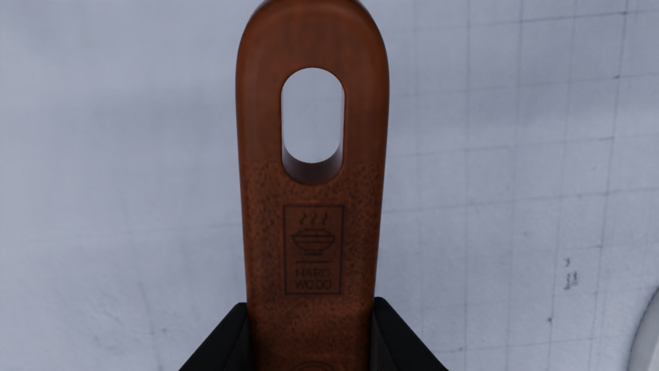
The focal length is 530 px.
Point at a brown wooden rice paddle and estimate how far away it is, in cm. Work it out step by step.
Pixel: (292, 247)
Opposite edges: (239, 185), (383, 185)
Apparent size = 383 - 239 = 144 px
Real size ≈ 2.5 cm
Distance = focal length × real size / apparent size = 530 × 2.5 / 144 = 9.2 cm
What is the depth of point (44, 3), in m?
0.185
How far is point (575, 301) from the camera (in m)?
0.235
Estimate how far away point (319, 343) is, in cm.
10.7
